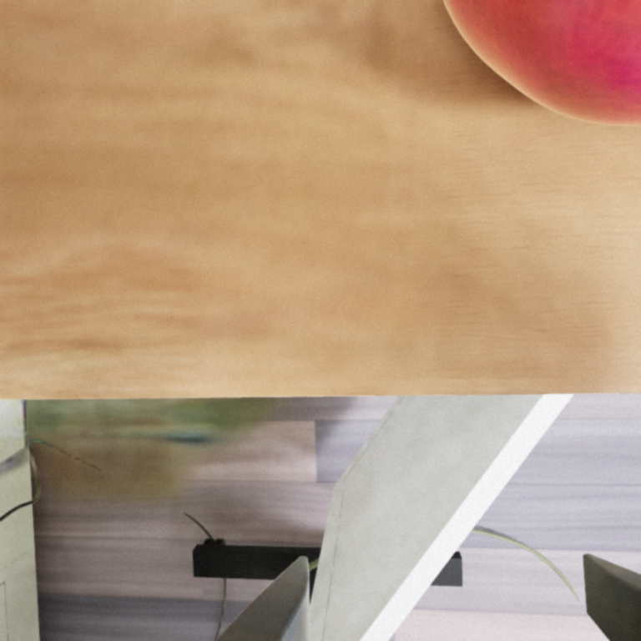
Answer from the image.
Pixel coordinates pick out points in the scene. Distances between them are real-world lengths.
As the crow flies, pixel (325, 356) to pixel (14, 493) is 125.1 centimetres.
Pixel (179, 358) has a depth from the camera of 12.6 centimetres.
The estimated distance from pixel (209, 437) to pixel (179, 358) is 104.5 centimetres.
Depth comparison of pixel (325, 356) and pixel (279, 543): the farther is pixel (279, 543).
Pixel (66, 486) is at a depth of 115.3 centimetres.
